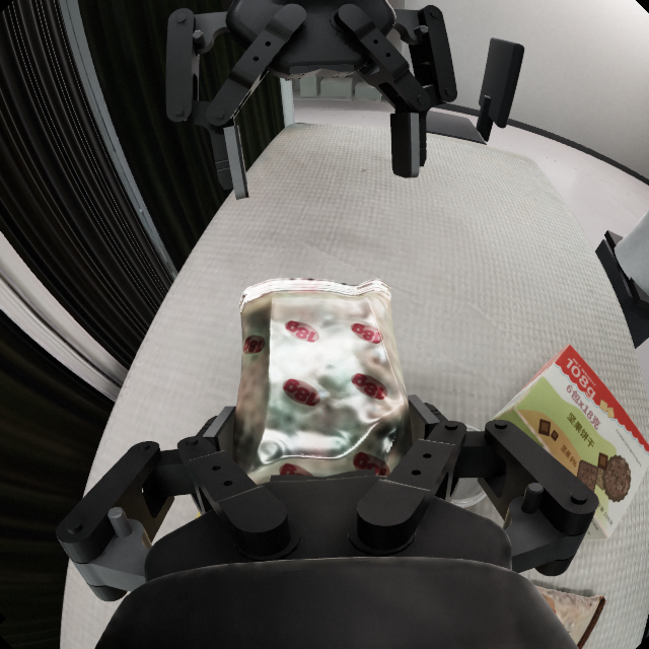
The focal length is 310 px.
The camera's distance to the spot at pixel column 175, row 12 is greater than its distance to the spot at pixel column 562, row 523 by 28 millimeters.
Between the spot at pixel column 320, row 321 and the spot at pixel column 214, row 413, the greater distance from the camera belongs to the spot at pixel column 214, row 413.
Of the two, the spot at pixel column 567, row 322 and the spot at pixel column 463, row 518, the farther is the spot at pixel column 567, row 322.
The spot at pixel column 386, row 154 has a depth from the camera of 505 millimeters.
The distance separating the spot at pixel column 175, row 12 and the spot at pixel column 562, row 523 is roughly 225 millimeters.
